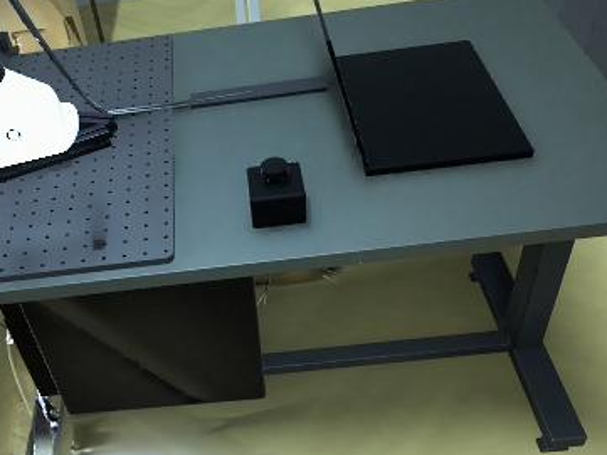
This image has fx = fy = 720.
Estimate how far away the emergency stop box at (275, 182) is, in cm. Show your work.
True size ≈ 9.9 cm
Edge pixels: (273, 158), (280, 226)
Size in the image = √((280 - 273)² + (226 - 158)²) = 68 px
Depth = focal length × true size / size in the image = 720 × 9.9 / 68 = 104.8 cm
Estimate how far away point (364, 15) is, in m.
1.46
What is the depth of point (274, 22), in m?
1.48
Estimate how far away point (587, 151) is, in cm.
108.3
